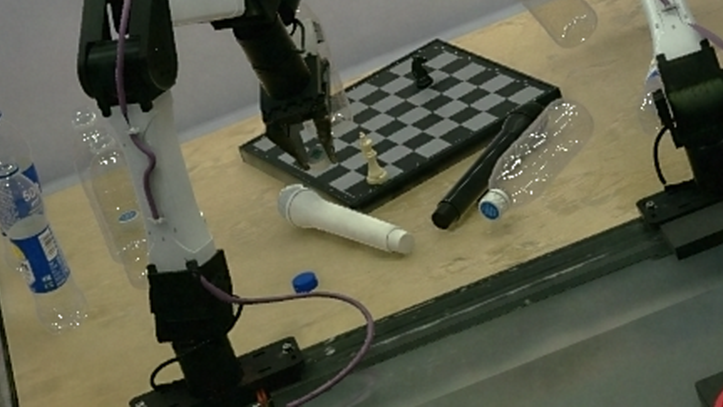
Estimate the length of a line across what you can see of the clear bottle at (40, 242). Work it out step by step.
Physical size: about 5.2 cm
Endpoints: (15, 253), (55, 236)
Size in the image = sqrt((55 - 15)^2 + (253 - 236)^2) = 43 px
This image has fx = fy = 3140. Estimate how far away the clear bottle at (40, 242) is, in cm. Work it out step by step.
Depth = focal length * physical size / size in the image = 3140 * 5.2 / 43 = 379.7 cm
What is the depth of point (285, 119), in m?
3.684
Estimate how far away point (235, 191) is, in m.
3.988
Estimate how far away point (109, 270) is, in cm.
389.9
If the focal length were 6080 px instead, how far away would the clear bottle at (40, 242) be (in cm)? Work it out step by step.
Depth = focal length * physical size / size in the image = 6080 * 5.2 / 43 = 735.3 cm
